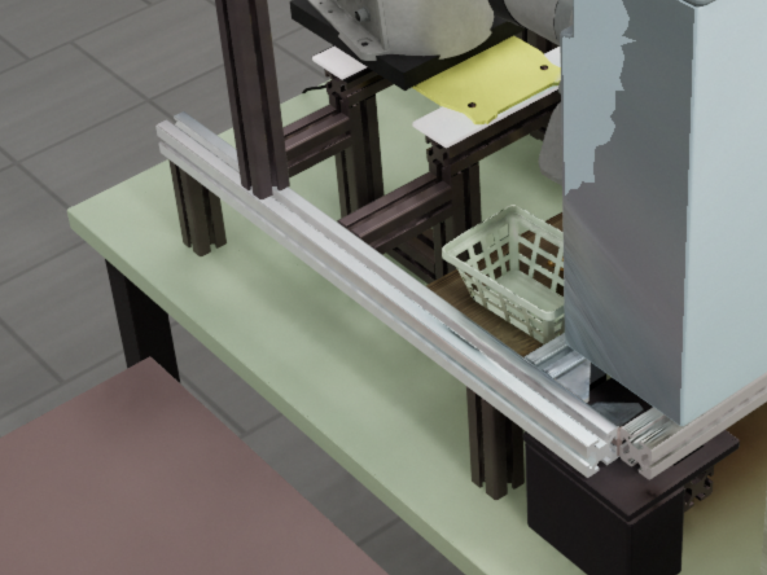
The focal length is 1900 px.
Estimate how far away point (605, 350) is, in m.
1.719
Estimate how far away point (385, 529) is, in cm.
283.7
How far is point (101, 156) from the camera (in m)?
3.662
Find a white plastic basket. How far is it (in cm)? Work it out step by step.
Pixel: (512, 304)
Opposite edges: (490, 310), (545, 222)
Apparent size = √((545 − 490)² + (310 − 222)²) = 104 px
Physical size ≈ 10.3 cm
Distance from the camera = focal length × physical size / apparent size = 1900 × 10.3 / 104 = 188.2 cm
